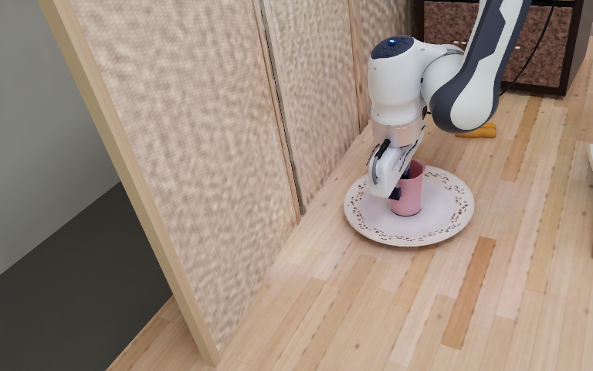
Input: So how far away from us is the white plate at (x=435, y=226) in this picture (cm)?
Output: 98.7 cm
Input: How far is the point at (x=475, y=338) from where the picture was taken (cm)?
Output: 78.2 cm
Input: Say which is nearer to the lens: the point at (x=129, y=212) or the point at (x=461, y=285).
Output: the point at (x=461, y=285)
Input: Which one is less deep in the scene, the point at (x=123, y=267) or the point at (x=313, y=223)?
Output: the point at (x=313, y=223)
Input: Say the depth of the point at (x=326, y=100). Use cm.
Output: 109.3 cm
